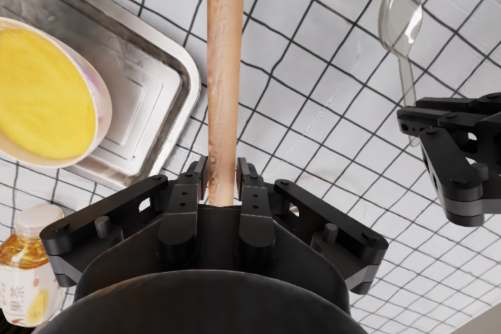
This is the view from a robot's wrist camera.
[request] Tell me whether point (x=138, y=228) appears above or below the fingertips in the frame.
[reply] Point (x=138, y=228) appears below the fingertips in the frame.
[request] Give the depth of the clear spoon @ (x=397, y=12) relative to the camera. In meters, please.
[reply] About 0.13 meters from the camera.
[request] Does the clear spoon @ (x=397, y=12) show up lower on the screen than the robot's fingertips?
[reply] No.
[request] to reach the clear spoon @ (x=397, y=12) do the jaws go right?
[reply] Yes
